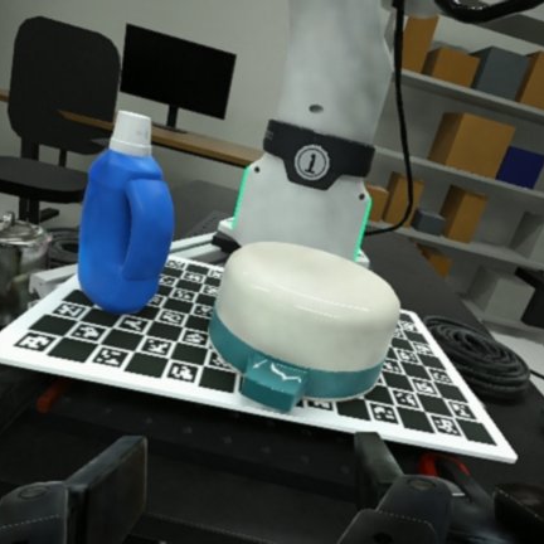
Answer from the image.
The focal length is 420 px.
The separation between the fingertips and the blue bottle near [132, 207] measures seventeen centimetres.
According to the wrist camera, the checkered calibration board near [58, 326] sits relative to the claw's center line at four centimetres up.
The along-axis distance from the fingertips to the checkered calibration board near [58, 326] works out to eleven centimetres.
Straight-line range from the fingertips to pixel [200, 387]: ten centimetres.
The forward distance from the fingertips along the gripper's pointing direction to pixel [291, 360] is ten centimetres.
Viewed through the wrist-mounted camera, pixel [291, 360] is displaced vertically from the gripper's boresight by two centimetres up.
